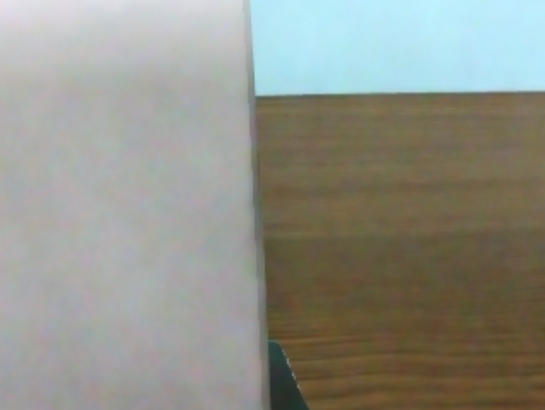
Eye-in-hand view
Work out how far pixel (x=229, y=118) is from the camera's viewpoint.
It's roughly 34 millimeters from the lens.
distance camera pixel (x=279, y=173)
That's 321 millimeters.
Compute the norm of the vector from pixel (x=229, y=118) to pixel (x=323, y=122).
About 336 millimeters apart.
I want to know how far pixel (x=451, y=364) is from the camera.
Close to 216 millimeters.
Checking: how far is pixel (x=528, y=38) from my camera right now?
It's roughly 377 millimeters from the lens.
